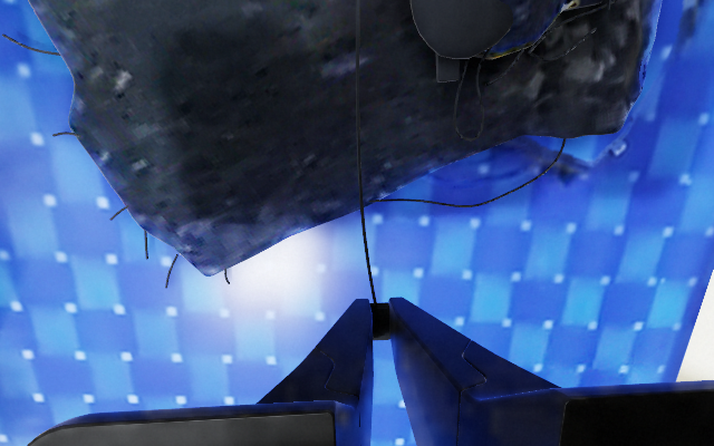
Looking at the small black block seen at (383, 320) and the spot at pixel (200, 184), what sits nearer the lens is the small black block seen at (383, 320).
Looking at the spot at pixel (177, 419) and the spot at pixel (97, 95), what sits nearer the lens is the spot at pixel (177, 419).
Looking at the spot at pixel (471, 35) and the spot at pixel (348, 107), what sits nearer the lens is the spot at pixel (471, 35).
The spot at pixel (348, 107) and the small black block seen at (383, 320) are 78 millimetres apart.
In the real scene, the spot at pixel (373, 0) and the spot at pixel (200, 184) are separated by 89 millimetres, point to point.
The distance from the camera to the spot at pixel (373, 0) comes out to 119 millimetres.
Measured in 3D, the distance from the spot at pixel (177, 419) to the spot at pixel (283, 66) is 116 millimetres.
